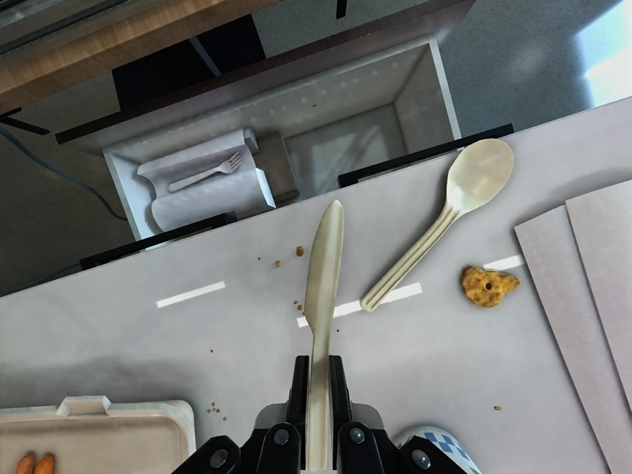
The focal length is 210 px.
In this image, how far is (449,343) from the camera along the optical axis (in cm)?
15.9

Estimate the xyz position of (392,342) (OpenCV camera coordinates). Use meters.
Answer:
(0.058, 0.080, 0.160)

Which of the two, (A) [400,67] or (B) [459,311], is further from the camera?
(A) [400,67]

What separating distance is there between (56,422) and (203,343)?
13.7cm

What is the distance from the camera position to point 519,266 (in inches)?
6.02

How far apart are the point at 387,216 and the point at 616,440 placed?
23.1cm

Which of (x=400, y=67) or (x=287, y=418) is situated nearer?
(x=287, y=418)

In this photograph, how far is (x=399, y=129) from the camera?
57.1 cm

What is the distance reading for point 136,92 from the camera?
2.406 feet

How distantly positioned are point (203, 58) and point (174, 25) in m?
0.36

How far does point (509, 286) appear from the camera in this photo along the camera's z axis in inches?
5.90

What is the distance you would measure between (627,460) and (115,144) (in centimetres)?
74.5

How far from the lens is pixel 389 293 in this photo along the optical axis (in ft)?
0.52

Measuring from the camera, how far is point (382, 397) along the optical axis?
0.16 meters

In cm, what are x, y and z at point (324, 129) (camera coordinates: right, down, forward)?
(2.2, -29.5, 57.7)

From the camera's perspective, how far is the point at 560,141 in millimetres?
146

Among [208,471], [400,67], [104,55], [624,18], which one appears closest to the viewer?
[208,471]

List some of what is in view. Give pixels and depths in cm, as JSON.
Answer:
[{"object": "pale yellow plastic knife", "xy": [317, 445], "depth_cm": 11.9}, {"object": "pale yellow spoon", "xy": [470, 170], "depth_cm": 14.7}, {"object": "white utensil", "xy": [226, 170], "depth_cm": 45.6}]
